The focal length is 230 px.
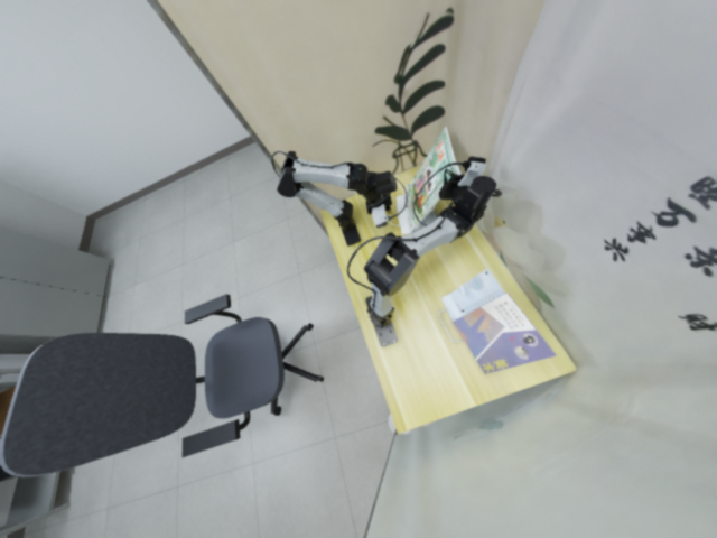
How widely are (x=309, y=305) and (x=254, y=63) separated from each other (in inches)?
57.59

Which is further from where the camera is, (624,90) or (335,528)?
(335,528)

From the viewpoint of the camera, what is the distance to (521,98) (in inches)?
20.18

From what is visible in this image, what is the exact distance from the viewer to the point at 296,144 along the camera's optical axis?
33.32 inches

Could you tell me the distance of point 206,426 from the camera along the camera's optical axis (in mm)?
1665

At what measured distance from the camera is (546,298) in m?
0.70

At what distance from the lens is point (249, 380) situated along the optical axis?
1208mm

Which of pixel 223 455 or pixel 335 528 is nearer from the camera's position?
pixel 335 528

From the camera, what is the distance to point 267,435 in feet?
5.06

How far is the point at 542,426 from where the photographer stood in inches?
22.90

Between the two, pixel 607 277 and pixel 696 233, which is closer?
pixel 696 233

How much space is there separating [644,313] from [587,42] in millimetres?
481

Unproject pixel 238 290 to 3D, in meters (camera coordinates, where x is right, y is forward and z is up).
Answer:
(-1.078, 2.018, -0.195)

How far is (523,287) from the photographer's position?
2.613 feet

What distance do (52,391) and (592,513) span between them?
1.46 meters

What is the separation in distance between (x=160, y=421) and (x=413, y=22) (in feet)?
5.70

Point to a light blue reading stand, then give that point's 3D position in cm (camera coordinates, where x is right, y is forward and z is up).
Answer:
(482, 286), at (40.2, 73.3, -5.6)

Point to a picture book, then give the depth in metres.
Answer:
(505,328), 0.671 metres

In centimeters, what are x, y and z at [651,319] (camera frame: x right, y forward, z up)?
(55.3, 42.6, -9.6)
